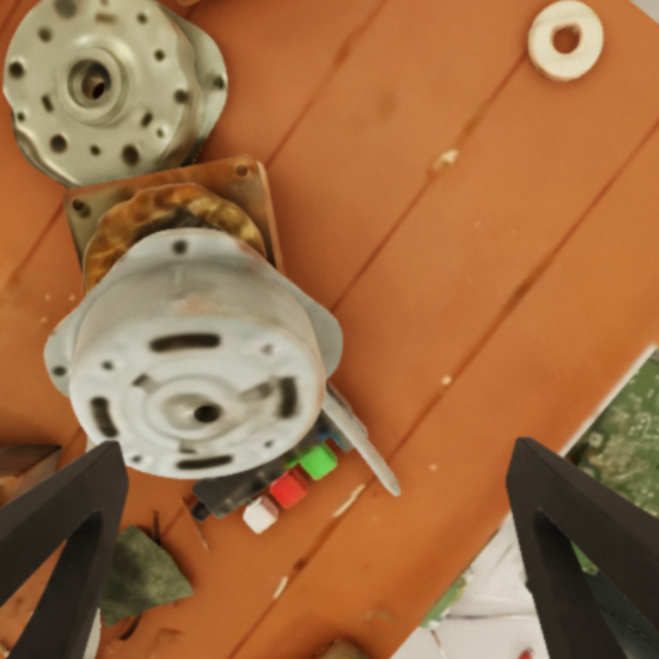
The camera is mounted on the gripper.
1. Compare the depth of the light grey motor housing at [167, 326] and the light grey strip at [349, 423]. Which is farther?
light grey strip
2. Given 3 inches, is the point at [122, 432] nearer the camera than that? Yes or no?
No.
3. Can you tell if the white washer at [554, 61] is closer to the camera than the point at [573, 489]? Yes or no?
No.
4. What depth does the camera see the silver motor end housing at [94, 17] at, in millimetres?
188
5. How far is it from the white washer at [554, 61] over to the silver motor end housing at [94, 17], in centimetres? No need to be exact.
18
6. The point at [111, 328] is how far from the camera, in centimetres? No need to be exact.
14
